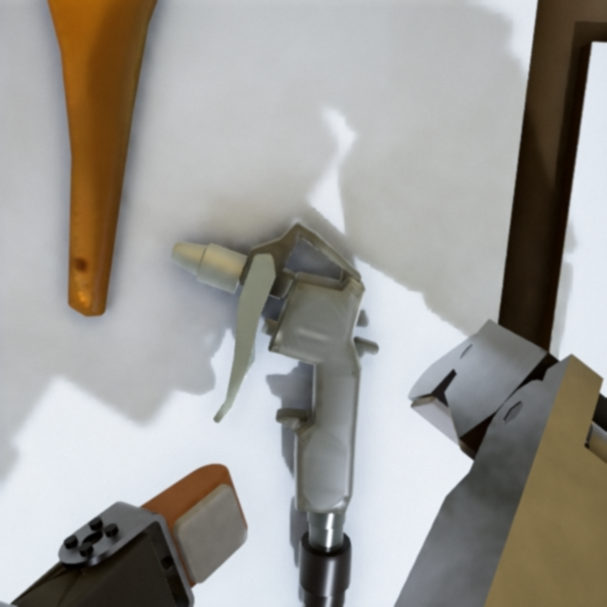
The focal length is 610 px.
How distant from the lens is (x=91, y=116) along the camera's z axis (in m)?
0.221

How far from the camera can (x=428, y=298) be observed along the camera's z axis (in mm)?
243

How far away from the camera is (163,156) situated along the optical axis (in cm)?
23.1

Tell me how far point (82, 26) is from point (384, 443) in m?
0.195

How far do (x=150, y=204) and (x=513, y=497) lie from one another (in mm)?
187

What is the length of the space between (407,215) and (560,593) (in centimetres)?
17.5

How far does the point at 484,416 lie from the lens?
11.7 cm

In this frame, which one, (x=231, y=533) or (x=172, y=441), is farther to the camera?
(x=172, y=441)

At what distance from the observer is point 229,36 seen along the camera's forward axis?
0.222m

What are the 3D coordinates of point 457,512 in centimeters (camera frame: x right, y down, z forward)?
(2.4, 3.3, 9.6)

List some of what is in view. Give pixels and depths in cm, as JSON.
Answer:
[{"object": "grey air blow gun", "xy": [324, 481], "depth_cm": 23.6}]

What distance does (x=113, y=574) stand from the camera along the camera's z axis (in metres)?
0.169

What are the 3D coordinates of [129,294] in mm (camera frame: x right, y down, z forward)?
(-69, -4, 243)

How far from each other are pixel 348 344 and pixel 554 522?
14.6cm

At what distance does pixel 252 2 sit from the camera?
22.0cm

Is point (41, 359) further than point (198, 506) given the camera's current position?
Yes

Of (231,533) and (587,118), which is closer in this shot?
(231,533)

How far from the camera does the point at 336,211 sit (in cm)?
23.6
